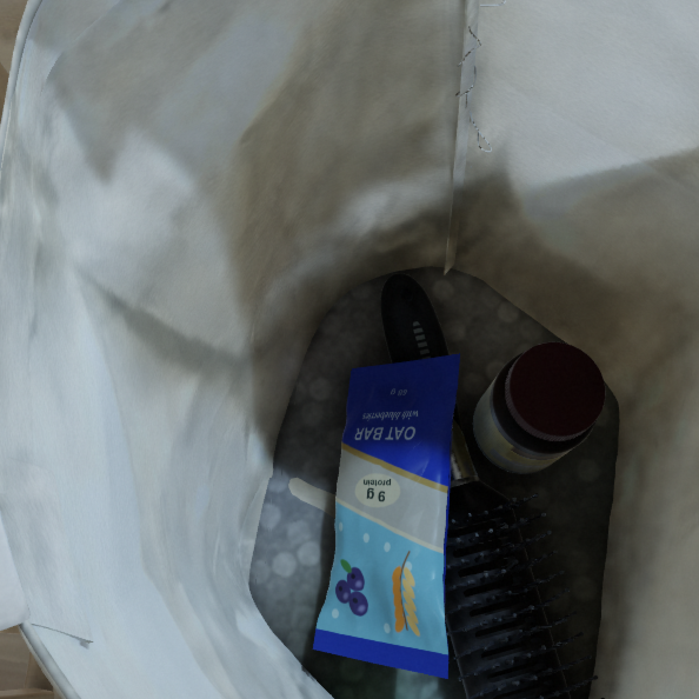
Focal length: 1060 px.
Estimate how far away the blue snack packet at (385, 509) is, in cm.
47.9
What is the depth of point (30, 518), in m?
0.225
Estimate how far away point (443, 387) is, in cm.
48.5
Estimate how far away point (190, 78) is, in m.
0.326
